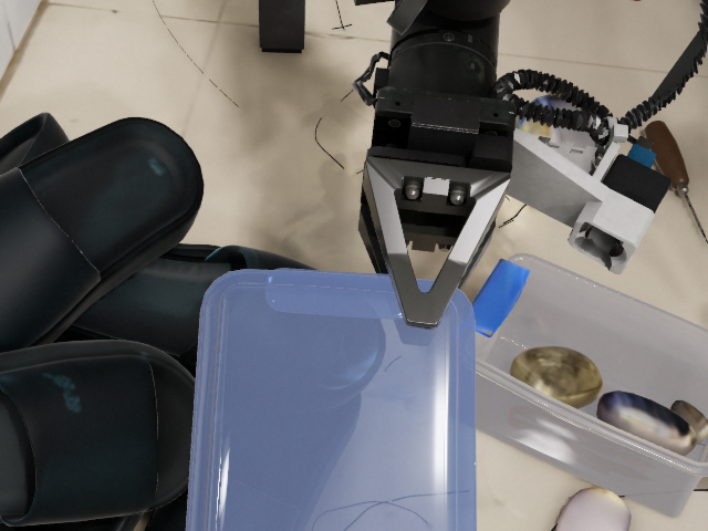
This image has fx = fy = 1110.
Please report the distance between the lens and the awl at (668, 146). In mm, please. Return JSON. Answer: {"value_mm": 968}
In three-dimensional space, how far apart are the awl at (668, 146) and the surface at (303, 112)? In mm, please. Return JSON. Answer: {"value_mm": 323}
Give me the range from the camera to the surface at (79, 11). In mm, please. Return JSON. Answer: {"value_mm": 1087}
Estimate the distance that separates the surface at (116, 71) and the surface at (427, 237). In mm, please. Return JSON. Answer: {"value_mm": 570}
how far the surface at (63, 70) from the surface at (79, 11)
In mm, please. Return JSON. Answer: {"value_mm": 88}
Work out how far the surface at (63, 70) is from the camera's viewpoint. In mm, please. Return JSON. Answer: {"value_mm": 1031}
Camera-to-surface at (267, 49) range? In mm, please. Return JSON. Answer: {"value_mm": 1057}
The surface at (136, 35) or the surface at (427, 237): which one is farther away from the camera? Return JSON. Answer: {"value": "surface at (136, 35)"}
